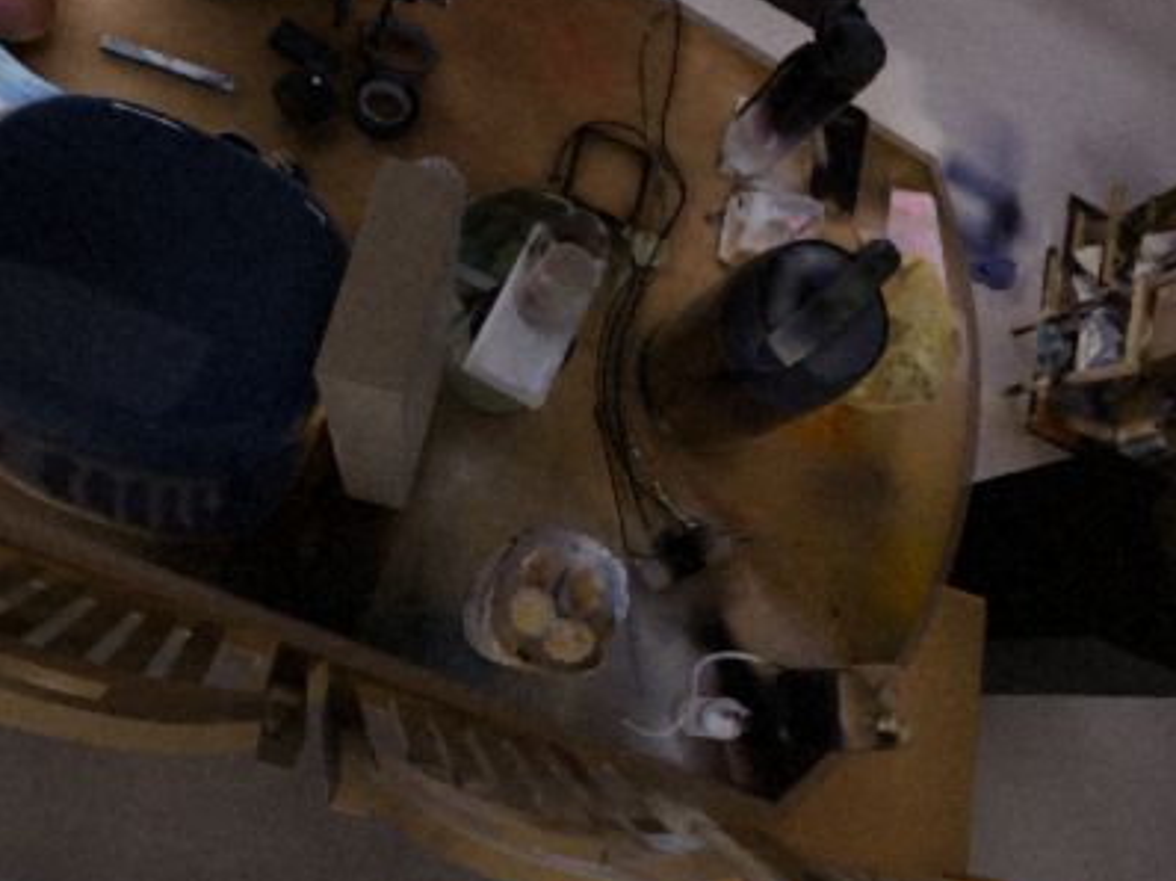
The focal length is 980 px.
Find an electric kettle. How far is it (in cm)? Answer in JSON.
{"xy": [796, 297], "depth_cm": 81.8}
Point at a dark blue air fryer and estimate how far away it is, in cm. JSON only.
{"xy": [96, 350], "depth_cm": 54.6}
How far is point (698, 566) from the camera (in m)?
0.97
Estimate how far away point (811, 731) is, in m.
0.91
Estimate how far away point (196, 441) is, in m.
0.56
